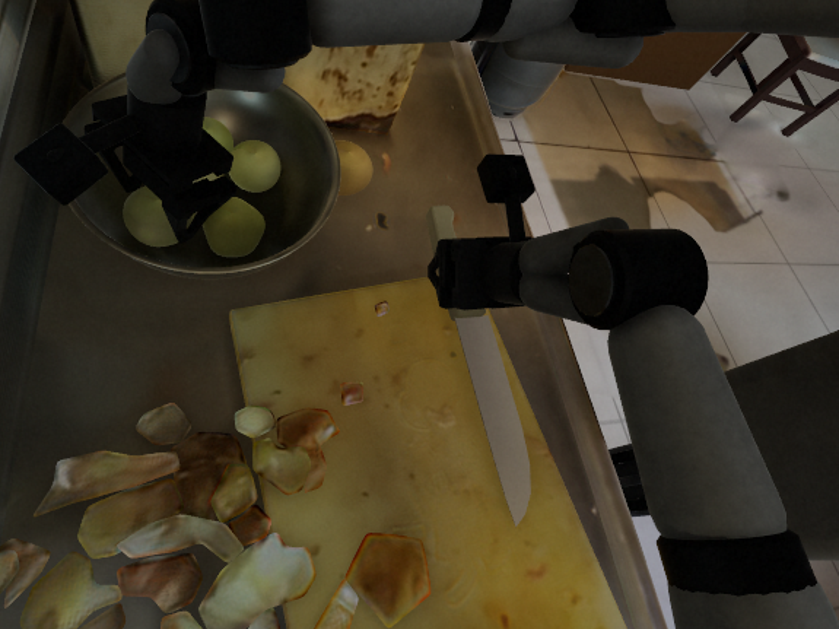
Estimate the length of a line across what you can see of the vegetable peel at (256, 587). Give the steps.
Actual size ≈ 4.3 cm
Edge pixels: (239, 556), (268, 608)
Size in pixels = sqrt((268 - 239)^2 + (608 - 556)^2) = 60 px
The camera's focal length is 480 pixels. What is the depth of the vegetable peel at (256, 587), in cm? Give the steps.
Depth = focal length * actual size / size in pixels = 480 * 4.3 / 60 = 34.4 cm
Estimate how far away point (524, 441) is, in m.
0.476
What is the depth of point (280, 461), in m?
0.410
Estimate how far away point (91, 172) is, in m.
0.343
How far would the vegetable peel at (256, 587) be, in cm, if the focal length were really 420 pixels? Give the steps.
Depth = focal length * actual size / size in pixels = 420 * 4.3 / 60 = 30.1 cm
